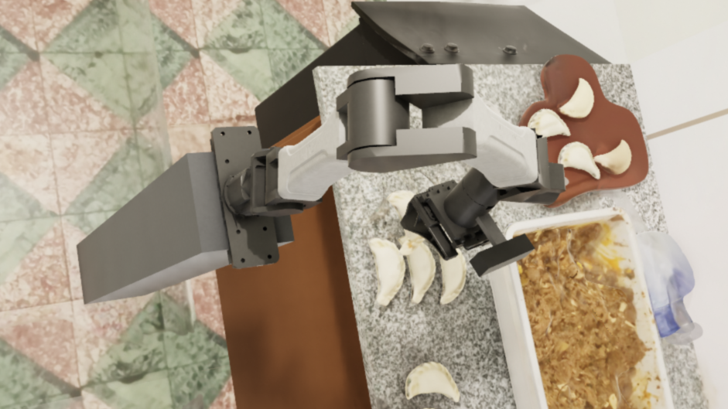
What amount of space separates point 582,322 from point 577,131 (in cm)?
35.8

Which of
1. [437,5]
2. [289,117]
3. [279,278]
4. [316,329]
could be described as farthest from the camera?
[289,117]

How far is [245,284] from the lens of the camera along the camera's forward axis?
5.585ft

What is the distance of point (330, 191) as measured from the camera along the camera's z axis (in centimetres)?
132.8

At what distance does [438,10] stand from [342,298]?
0.677 metres

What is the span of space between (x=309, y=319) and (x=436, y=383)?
1.163ft

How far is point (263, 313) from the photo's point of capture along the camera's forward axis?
163.1cm

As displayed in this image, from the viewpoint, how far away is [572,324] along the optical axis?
4.270 feet

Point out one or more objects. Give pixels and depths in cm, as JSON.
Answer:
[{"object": "uncooked empanada", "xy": [386, 257], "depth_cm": 116.2}]

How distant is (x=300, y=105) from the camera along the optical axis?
1848 millimetres

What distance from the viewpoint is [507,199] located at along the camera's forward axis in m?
0.946

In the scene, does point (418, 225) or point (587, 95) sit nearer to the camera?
point (418, 225)

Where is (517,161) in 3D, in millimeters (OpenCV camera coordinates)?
(169, -47, 845)

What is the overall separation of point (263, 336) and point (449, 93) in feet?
3.377

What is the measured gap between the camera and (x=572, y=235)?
4.479ft

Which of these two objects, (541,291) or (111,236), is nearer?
(541,291)

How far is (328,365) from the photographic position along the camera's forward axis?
4.577 feet

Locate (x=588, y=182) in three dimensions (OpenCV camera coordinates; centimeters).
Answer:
(41.5, -4.1, 141.7)
